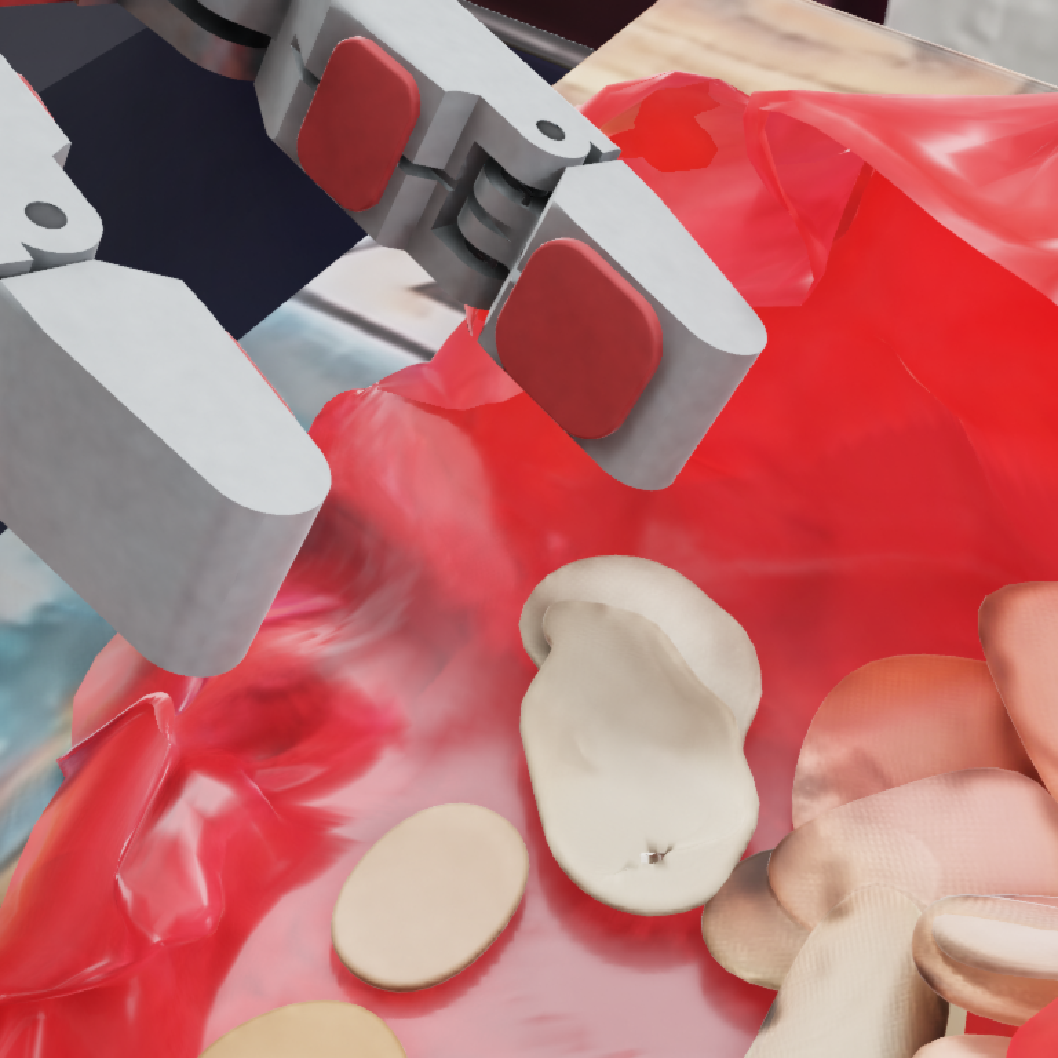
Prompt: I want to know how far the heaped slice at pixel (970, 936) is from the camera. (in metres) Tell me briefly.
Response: Roughly 0.274 m.

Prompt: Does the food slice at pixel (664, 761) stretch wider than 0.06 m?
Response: No.

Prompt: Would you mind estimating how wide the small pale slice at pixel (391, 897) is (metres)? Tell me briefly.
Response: The small pale slice at pixel (391, 897): about 0.040 m.

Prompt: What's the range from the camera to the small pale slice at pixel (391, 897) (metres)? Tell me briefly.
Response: It's roughly 0.319 m from the lens.

